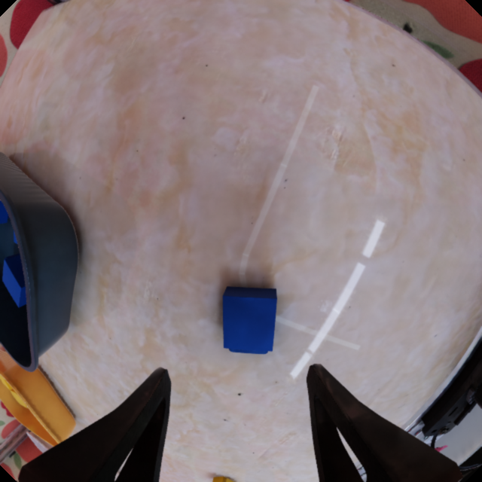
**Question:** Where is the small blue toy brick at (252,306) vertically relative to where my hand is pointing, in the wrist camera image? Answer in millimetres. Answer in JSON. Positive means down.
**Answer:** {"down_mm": -8}

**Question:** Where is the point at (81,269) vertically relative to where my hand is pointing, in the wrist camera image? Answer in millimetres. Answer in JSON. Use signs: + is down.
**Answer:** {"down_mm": -11}

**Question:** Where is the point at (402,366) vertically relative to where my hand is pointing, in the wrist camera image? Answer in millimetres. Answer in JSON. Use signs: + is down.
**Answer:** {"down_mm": 64}

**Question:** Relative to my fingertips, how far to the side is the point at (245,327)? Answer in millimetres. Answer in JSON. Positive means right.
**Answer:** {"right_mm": 5}

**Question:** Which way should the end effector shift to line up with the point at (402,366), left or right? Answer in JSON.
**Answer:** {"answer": "right"}

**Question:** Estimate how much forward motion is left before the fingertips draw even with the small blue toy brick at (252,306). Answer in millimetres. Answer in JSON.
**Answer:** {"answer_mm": 47}

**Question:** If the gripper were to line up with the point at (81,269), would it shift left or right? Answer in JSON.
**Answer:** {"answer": "left"}

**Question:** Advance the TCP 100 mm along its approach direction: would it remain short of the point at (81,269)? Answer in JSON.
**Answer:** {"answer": false}

